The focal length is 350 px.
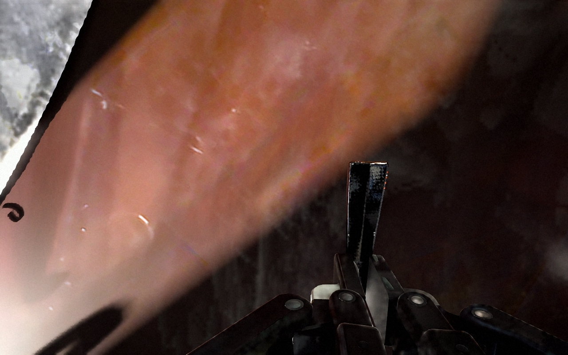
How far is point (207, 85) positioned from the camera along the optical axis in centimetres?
20.2

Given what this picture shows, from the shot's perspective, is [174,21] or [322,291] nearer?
[322,291]

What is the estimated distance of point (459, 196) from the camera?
0.705 feet

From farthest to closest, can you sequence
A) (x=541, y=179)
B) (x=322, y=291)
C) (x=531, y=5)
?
(x=541, y=179) → (x=531, y=5) → (x=322, y=291)

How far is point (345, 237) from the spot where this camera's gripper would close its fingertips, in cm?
6.3

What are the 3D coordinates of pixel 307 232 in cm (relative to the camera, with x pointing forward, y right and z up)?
(22.6, 1.5, -3.6)

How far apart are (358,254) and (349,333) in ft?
0.222

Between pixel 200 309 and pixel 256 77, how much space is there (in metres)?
0.165

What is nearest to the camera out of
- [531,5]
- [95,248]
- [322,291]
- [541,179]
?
[322,291]

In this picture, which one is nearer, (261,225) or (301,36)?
(301,36)

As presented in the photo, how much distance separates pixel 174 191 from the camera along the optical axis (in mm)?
221

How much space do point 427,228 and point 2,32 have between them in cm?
27.7

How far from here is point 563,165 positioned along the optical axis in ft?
0.679

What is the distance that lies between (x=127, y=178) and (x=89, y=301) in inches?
3.97

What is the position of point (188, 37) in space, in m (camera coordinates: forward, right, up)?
(0.195, -0.054, 0.079)

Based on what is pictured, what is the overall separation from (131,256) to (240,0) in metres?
0.177

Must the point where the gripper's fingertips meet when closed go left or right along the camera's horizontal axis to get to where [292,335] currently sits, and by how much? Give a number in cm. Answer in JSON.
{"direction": "left", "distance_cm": 3.2}

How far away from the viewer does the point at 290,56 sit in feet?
0.642

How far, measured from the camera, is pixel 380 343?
8.9 cm

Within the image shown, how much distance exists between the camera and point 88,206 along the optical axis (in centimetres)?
22.7

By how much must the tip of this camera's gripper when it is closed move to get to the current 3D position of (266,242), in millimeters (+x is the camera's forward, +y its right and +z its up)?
(65, -46, 2)

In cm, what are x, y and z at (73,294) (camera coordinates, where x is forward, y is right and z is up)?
(24.7, -15.0, -8.4)

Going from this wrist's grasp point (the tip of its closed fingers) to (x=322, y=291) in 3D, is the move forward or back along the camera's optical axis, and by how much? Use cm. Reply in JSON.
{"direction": "back", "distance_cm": 3.2}

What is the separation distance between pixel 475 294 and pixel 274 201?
151 mm

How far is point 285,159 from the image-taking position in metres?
0.213

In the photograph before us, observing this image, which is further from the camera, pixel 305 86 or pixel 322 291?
pixel 305 86

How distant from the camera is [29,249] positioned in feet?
0.780
